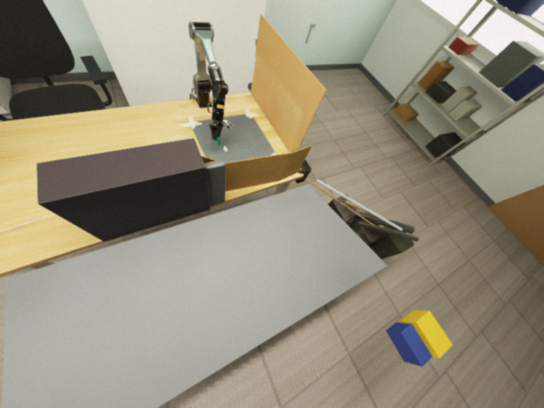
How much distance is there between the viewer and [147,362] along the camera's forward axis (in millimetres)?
656

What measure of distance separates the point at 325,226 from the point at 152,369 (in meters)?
0.890

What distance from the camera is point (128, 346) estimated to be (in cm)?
66.4

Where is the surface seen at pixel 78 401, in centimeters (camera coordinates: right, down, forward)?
(-56.9, 58.3, 58.5)

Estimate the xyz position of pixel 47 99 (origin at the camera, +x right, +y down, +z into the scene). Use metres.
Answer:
(-1.519, -0.708, 1.344)

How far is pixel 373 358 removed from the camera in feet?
4.880

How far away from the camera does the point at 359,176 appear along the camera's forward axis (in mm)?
2341

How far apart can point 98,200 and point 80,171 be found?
9.3 centimetres

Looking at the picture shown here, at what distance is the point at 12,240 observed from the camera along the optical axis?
0.727 m

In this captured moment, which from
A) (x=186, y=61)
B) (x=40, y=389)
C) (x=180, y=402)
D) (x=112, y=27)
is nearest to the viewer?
(x=40, y=389)

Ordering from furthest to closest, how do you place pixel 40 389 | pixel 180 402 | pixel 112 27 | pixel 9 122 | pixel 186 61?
pixel 186 61 → pixel 112 27 → pixel 180 402 → pixel 9 122 → pixel 40 389

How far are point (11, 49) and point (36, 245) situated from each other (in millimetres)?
1332

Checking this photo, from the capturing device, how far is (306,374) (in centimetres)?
135.1

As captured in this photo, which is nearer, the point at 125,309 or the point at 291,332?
the point at 125,309

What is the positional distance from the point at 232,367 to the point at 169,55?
2.484m

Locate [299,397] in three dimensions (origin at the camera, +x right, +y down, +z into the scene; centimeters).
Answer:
(17.7, 125.6, 128.6)

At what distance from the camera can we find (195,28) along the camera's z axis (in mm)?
871

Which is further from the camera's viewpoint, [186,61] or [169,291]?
[186,61]

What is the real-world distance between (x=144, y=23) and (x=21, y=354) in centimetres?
203.7

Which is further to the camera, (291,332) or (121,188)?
(291,332)

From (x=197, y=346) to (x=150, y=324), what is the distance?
18.5 centimetres

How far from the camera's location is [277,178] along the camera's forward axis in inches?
42.47

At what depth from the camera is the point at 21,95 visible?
131.3 cm
